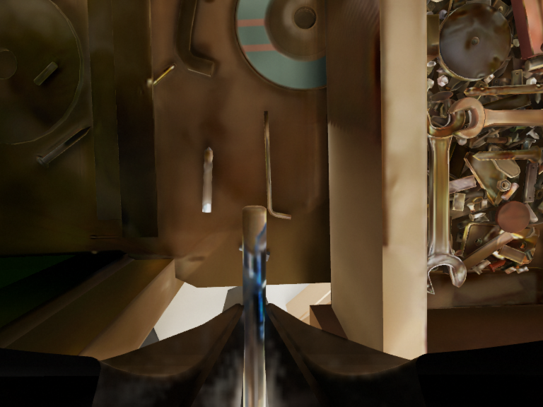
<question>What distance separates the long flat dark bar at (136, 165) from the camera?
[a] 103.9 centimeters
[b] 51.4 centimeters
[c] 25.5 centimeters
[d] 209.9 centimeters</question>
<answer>[c]</answer>
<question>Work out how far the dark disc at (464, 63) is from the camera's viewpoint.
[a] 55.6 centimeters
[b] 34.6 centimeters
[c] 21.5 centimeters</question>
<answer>[c]</answer>
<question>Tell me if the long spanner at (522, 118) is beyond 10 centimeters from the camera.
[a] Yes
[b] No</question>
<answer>[a]</answer>
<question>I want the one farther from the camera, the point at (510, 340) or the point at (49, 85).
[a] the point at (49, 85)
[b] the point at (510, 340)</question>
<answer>[a]</answer>
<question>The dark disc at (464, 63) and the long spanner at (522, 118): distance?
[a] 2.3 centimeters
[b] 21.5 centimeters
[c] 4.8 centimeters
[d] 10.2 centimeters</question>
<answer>[c]</answer>
